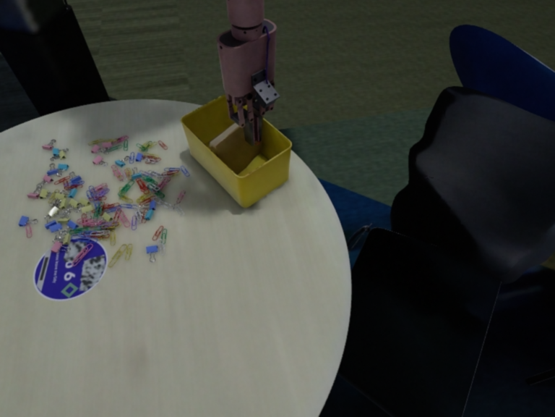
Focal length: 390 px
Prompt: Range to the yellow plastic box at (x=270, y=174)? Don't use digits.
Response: seventy-four centimetres

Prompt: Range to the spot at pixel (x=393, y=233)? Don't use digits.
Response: one hundred eight centimetres

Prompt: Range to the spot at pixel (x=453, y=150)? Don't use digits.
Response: eighty-eight centimetres

